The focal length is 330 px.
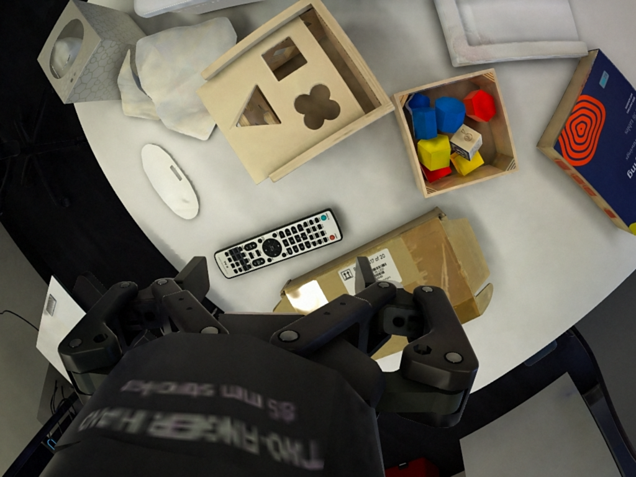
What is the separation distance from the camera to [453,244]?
0.402 meters

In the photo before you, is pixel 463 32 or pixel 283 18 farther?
pixel 463 32

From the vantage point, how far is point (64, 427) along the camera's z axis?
0.572 metres

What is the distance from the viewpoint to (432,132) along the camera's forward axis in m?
0.357

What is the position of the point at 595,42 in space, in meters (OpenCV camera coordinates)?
(0.425, -0.301, 0.303)

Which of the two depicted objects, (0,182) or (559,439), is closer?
(0,182)

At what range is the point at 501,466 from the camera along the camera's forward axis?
127.7 cm

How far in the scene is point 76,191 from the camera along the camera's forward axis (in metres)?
1.398

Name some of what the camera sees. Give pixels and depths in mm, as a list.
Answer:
- wooden shape sorter cube (331, 100): 405 mm
- white oval plate (177, 191): 488 mm
- yellow pentagon block (433, 154): 351 mm
- letter cube (466, 138): 350 mm

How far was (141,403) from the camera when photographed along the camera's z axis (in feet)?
0.141

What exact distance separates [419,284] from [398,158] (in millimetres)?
174

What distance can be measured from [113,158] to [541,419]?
2.126 metres

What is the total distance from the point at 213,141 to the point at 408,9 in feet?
1.105

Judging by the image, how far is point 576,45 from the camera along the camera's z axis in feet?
0.967

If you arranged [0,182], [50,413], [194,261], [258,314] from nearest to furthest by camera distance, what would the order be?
[258,314] → [194,261] → [50,413] → [0,182]

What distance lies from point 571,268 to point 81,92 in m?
0.814

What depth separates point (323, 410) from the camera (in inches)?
2.03

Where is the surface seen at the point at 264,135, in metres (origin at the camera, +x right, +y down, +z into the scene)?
(-0.054, -0.104, 0.313)
